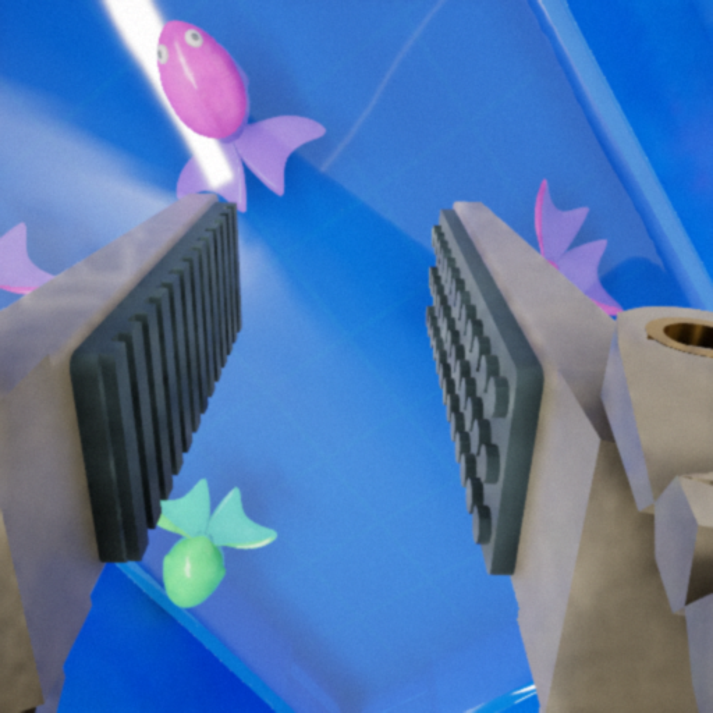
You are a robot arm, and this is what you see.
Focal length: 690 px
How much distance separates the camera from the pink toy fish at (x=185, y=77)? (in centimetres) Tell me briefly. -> Depth: 13.7 centimeters.
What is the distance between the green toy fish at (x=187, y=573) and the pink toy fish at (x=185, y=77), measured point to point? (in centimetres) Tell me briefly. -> Around 12.8 centimeters, point to point.
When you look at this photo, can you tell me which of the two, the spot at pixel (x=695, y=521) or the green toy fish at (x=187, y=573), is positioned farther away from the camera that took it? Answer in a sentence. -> It's the green toy fish at (x=187, y=573).
